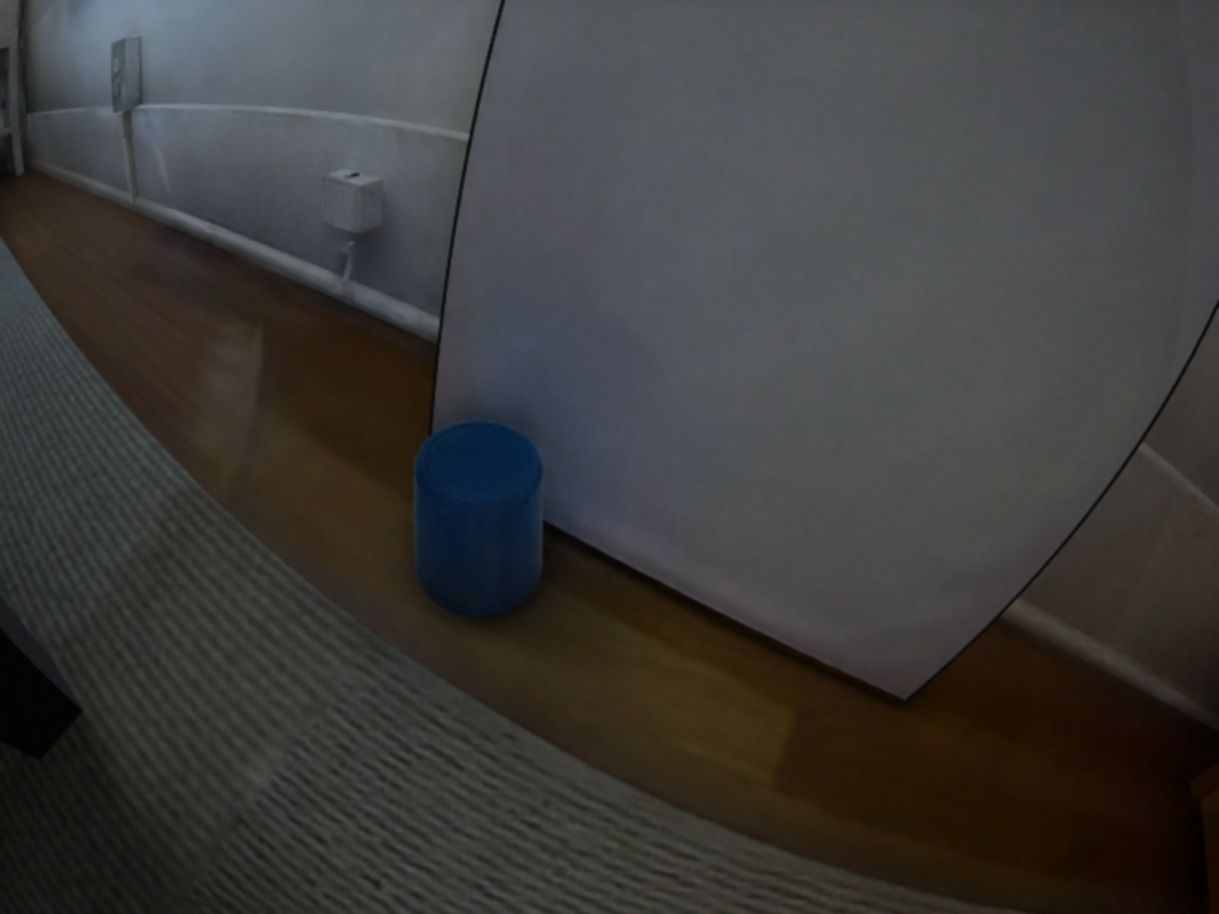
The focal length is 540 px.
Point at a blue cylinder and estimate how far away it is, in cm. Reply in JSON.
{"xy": [497, 464], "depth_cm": 24.8}
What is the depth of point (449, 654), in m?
0.26
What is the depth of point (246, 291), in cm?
46.5
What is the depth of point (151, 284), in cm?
45.0
